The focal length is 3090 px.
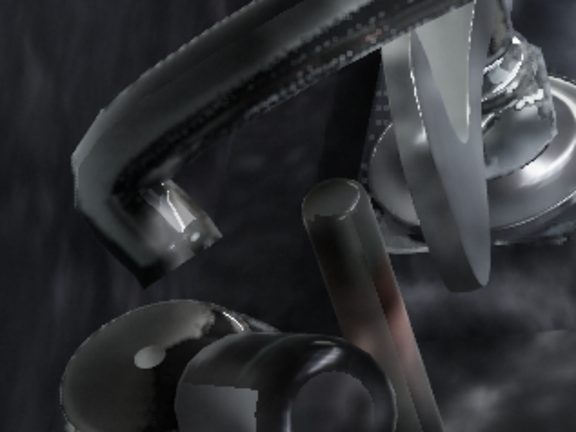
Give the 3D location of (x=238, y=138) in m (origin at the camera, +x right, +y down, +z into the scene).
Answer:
(-0.009, -0.015, 0.597)

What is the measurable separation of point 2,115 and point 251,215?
106 mm

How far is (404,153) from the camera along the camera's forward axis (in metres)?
0.413

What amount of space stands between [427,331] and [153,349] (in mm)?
143

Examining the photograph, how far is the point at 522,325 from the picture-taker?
53.3cm

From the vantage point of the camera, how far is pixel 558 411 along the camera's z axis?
0.518 m

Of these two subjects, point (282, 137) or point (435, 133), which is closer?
point (435, 133)

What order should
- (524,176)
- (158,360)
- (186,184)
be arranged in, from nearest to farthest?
(158,360) → (524,176) → (186,184)

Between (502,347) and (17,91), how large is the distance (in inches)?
3.98

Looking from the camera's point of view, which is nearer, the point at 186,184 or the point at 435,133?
the point at 435,133

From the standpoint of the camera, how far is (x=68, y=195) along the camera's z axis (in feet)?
1.657

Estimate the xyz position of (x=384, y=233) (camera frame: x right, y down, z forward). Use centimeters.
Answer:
(1.7, 0.3, 53.5)

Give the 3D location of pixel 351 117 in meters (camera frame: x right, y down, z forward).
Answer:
(0.012, -0.019, 0.593)

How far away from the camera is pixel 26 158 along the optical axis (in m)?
0.488

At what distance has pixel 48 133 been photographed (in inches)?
19.64

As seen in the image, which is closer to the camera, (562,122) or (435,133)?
(435,133)

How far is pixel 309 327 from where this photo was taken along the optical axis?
0.550 m

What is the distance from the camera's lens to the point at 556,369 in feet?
1.723

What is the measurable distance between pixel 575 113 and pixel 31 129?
0.104 metres

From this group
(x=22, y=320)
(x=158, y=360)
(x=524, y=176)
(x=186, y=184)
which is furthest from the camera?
(x=186, y=184)

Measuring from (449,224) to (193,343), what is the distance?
57 millimetres

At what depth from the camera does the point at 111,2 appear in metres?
0.535
